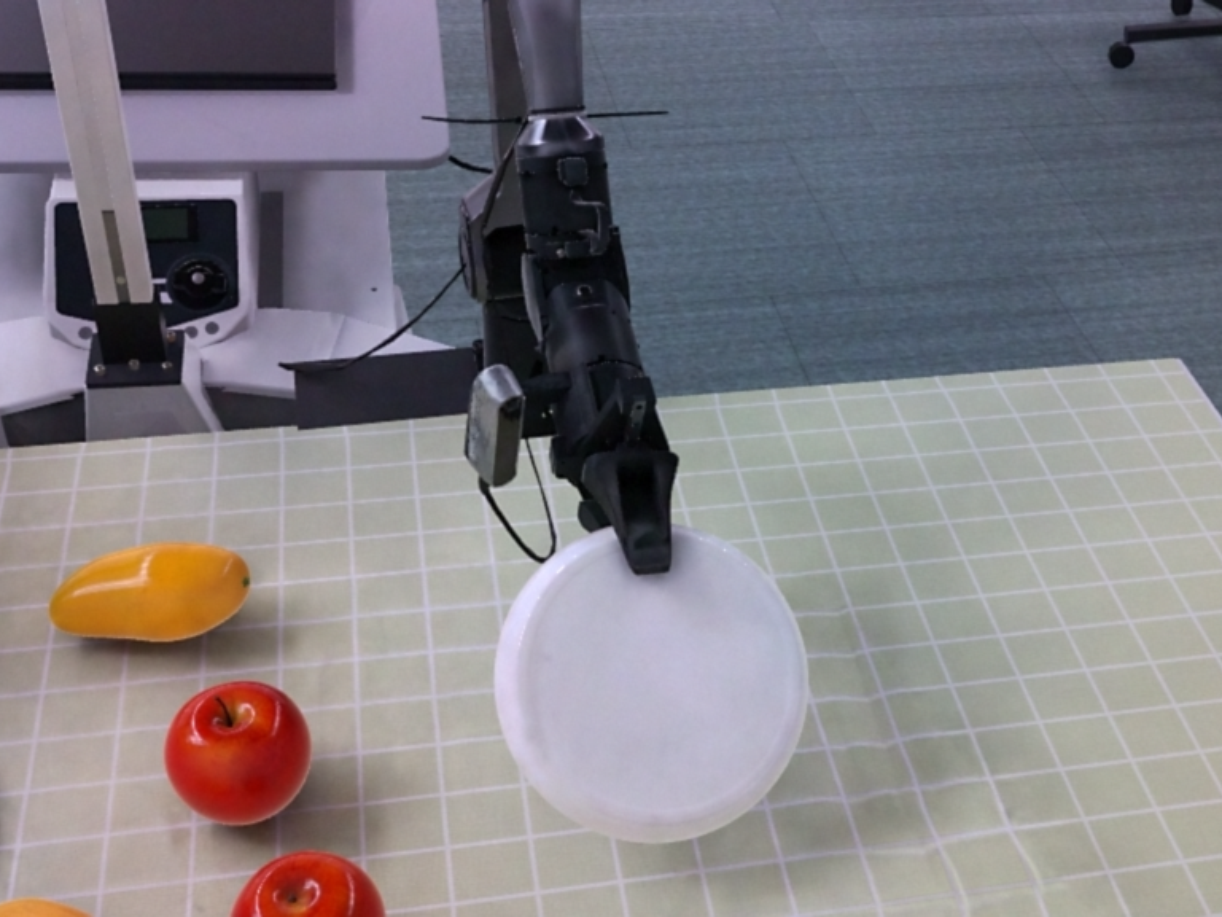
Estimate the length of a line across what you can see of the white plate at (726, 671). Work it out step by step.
Physical size ~ 17.8 cm
Edge pixels: (495, 683), (807, 683)
Apparent size = 807 - 495 = 312 px
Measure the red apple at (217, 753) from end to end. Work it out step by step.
Physical size ~ 7.9 cm
Edge pixels: (164, 753), (311, 753)
Apparent size = 311 - 164 = 147 px
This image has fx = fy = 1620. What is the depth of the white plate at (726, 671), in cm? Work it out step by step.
Depth = focal length * physical size / apparent size = 1620 * 17.8 / 312 = 92.4 cm
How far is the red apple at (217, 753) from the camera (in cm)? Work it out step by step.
Depth = focal length * physical size / apparent size = 1620 * 7.9 / 147 = 87.1 cm
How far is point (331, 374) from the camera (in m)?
1.273
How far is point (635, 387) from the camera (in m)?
0.911
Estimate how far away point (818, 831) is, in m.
0.962
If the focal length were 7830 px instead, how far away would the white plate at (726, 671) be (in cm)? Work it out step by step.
Depth = focal length * physical size / apparent size = 7830 * 17.8 / 312 = 446.7 cm
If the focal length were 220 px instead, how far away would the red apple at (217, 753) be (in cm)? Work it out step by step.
Depth = focal length * physical size / apparent size = 220 * 7.9 / 147 = 11.8 cm
